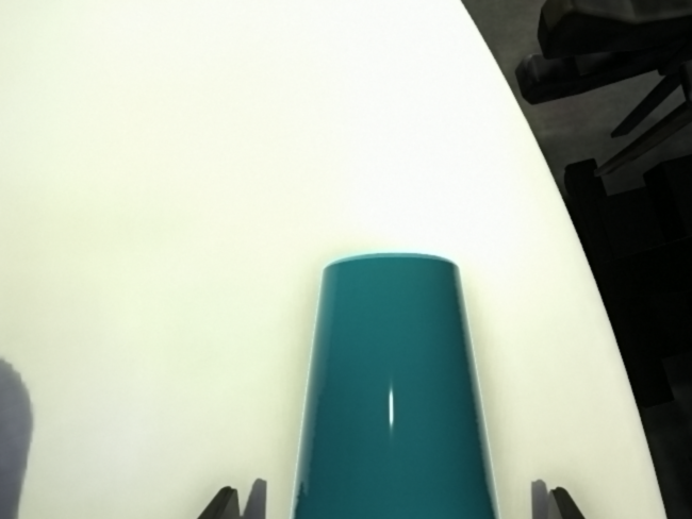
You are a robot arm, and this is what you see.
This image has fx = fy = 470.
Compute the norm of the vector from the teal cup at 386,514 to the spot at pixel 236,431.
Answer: Straight line: 2.2 inches.
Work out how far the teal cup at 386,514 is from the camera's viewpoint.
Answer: It's about 3.0 inches away.
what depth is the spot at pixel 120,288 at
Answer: It's roughly 5.2 inches from the lens.
